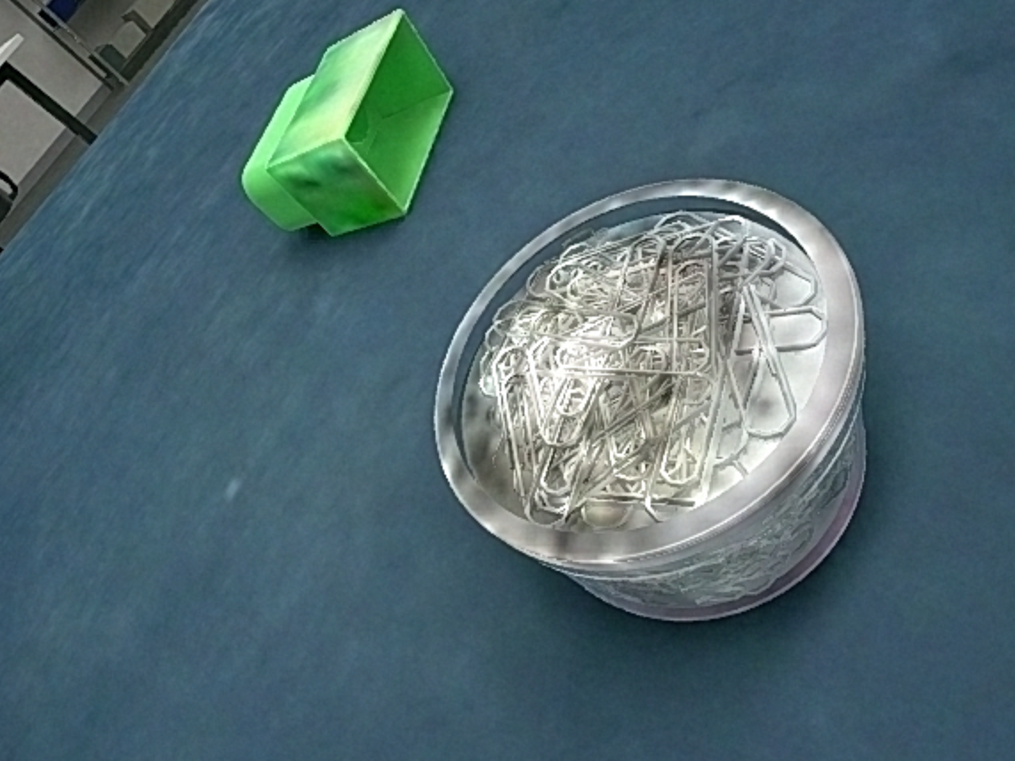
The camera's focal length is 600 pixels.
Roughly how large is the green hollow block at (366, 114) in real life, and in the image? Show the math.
Real size ~ 7.6 cm
Edge pixels: (306, 225), (414, 28)
Apparent size = sqrt((414 - 306)**2 + (225 - 28)**2) = 225 px
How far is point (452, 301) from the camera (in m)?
0.163
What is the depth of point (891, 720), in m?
0.077
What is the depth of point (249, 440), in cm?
18.2
